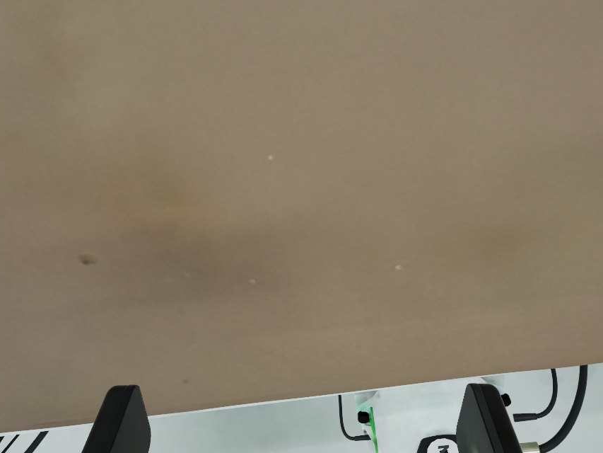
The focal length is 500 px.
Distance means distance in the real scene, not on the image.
The segment joining point (222, 223) and point (363, 297) has a length of 13.0 cm.
From the viewpoint of this photo, point (317, 187) is 35.5 cm away.
In camera coordinates, point (271, 387) has a depth of 47.5 cm.
For point (222, 223) versus point (295, 55), closer to the camera is point (295, 55).
From the lens, point (363, 297) is about 41.0 cm away.
